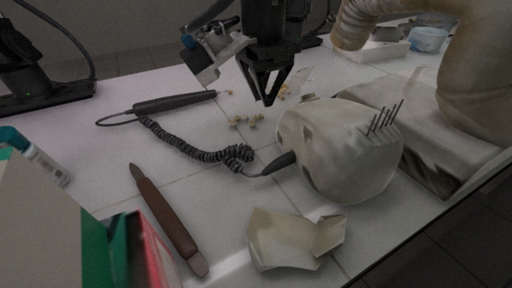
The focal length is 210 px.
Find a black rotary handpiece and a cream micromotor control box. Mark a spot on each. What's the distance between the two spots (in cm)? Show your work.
Black rotary handpiece: pixel (138, 111), depth ≈ 37.1 cm
Cream micromotor control box: pixel (320, 139), depth ≈ 22.8 cm
Offset in the image plane ≈ 28.1 cm
Depth offset = 37.1 - 22.8 = 14.3 cm
Total distance = sqrt(offset in the image plane^2 + depth offset^2) = sqrt(28.1^2 + 14.3^2) = 31.5 cm
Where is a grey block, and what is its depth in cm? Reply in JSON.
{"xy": [385, 34], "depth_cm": 54.6}
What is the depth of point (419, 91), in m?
0.303
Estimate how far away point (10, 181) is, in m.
0.082
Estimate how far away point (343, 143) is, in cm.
21.2
